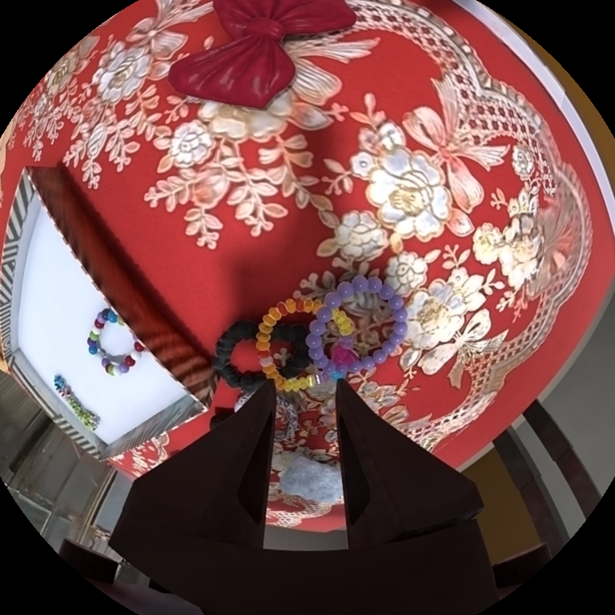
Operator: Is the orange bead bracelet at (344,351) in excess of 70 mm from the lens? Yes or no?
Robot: Yes.
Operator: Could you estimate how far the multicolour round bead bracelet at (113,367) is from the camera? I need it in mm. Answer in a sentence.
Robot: Its depth is about 152 mm.
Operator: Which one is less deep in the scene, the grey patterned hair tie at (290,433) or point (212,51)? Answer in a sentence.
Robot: Point (212,51) is closest.
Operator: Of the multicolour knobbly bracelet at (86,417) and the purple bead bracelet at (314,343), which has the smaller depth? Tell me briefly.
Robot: Looks like the purple bead bracelet.
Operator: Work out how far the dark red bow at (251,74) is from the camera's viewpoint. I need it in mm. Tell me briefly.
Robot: Around 80 mm.
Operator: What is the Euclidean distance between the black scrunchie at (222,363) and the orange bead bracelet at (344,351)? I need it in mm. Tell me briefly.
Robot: About 85 mm apart.
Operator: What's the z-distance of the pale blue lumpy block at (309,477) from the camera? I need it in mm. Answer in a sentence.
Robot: It's roughly 188 mm from the lens.
